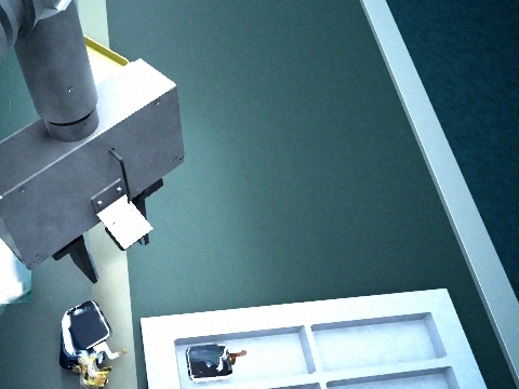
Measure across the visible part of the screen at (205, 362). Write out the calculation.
Physical span ≈ 5.2 cm
Edges: (187, 365), (235, 359)
Span in pixels = sqrt((235 - 187)^2 + (365 - 359)^2) = 48 px
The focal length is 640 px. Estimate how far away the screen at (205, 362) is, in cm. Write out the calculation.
Distance from the camera = focal length * physical span / span in pixels = 640 * 5.2 / 48 = 69.3 cm
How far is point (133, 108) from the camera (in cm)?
44.5
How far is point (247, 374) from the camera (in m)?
0.668
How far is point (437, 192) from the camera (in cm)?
84.5
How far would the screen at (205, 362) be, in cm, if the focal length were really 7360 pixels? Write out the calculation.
Distance from the camera = focal length * physical span / span in pixels = 7360 * 5.2 / 48 = 797.3 cm
